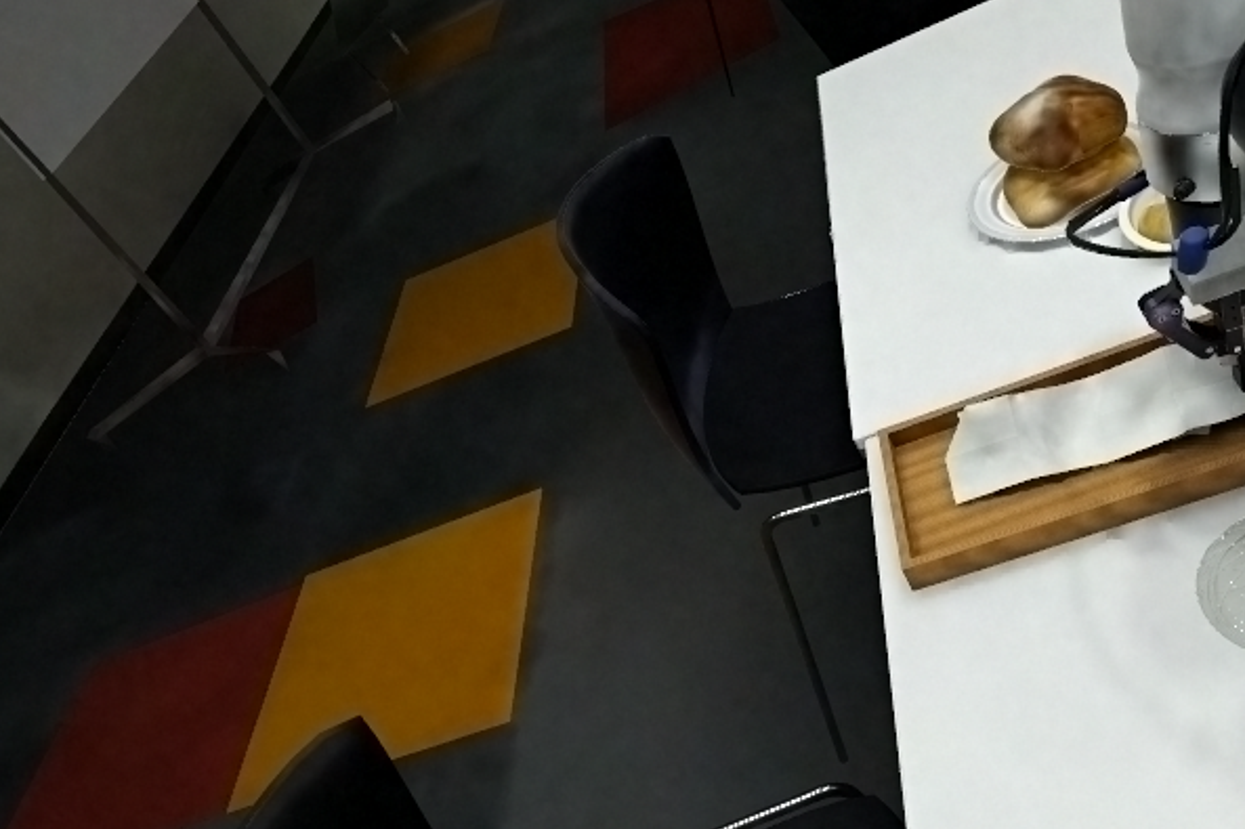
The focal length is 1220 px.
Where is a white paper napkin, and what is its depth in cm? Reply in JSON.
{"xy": [1143, 414], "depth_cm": 88.4}
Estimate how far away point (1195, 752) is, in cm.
71.7
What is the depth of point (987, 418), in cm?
92.8
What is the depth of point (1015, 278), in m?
1.114
